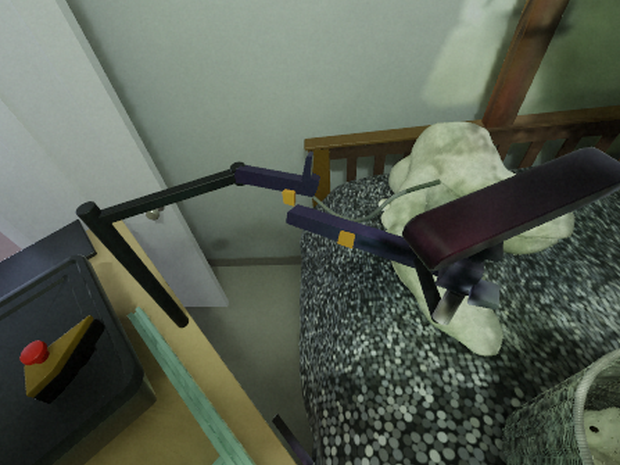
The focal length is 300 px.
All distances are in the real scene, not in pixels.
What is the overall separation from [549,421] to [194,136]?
1.259 meters

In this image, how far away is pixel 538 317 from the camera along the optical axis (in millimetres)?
795

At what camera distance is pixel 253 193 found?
141.4cm

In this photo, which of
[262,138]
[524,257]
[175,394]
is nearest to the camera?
[175,394]

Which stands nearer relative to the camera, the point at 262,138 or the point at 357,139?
the point at 357,139

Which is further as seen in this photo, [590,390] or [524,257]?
[524,257]

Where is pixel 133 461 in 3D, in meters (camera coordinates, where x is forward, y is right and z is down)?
(0.573, -0.367, 0.468)

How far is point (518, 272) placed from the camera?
0.868 metres

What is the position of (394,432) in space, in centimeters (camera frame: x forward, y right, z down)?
(63.8, 15.8, 39.7)

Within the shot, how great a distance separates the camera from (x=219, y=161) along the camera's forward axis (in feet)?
4.154

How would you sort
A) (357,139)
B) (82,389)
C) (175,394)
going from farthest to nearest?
(357,139), (175,394), (82,389)

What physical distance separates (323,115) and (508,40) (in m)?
0.584

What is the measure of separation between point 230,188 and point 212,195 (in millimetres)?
110

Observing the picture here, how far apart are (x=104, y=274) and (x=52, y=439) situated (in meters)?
0.561

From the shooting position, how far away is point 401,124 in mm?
1172

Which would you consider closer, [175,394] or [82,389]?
[82,389]

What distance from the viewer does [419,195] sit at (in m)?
0.906

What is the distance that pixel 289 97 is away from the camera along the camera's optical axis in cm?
106.8

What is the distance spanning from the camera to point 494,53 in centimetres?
100.4

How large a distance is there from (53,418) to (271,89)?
1063mm

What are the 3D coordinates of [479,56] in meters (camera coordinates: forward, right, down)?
(1.007, 0.518, -0.562)

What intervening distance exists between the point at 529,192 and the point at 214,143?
1.170 m

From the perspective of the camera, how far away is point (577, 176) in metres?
0.247
